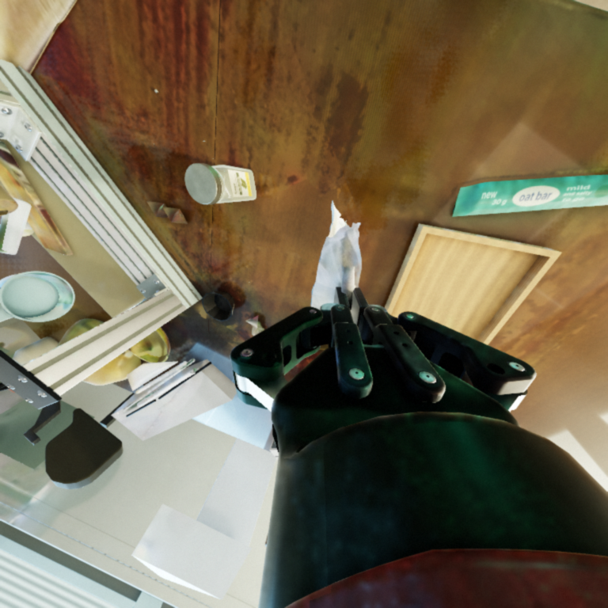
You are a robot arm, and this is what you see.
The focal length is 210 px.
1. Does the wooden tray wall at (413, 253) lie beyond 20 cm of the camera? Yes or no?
yes
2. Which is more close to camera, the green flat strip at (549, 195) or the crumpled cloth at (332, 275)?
the crumpled cloth
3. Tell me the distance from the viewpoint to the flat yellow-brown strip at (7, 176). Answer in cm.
38.4 cm
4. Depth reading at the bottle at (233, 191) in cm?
27.5 cm
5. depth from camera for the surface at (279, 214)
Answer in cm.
34.6 cm
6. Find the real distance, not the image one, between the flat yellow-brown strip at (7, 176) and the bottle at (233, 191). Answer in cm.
47.8 cm
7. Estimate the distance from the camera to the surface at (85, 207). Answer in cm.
37.2 cm
